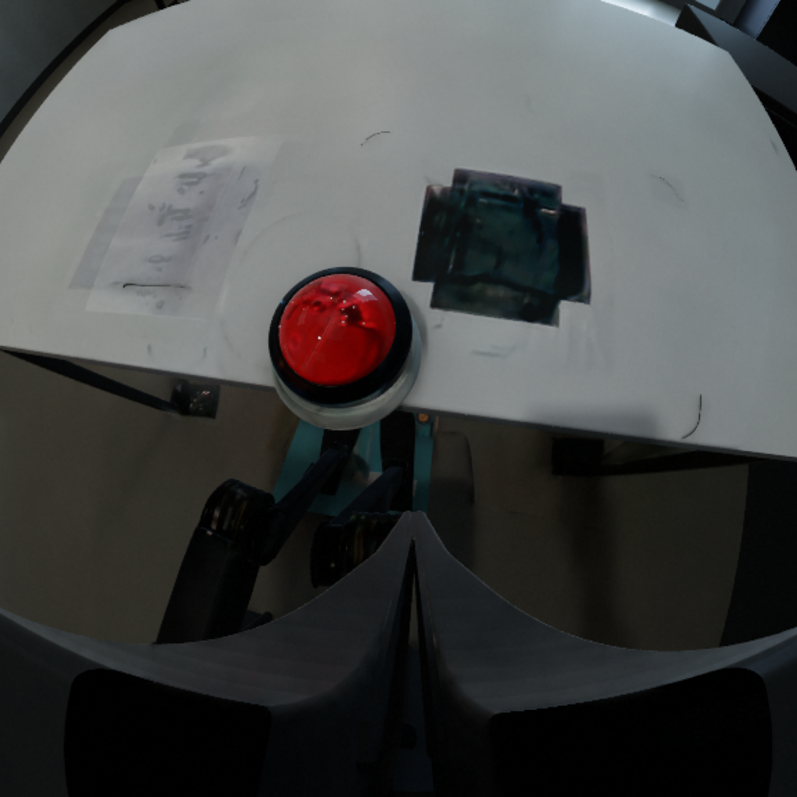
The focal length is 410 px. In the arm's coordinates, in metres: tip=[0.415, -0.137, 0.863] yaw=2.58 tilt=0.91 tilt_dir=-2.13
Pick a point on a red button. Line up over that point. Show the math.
Red button: pixel (349, 332)
Spot straight below the gripper: (419, 487)
Gap right in the image ≈ -0.042 m
Gap up in the image ≈ 0.100 m
Image right, in the arm's axes = (cos(yaw), sin(yaw)) = (cos(2.58), sin(2.58)) = (-0.846, 0.533)
Image up, in the arm's axes = (-sin(yaw), cos(yaw)) = (-0.533, -0.846)
Move = gap right × image right + gap up × image up = -0.042 × (-0.846, 0.533) + 0.100 × (-0.533, -0.846) = (-0.018, -0.107) m
Target = tip + move = (0.415, -0.137) + (-0.018, -0.107) = (0.397, -0.244) m
Distance to move = √((-0.018)² + (-0.107)²) = 0.109 m
Lined up to begin with (within 0.02 m)? 0.109 ≥ 0.02, so no
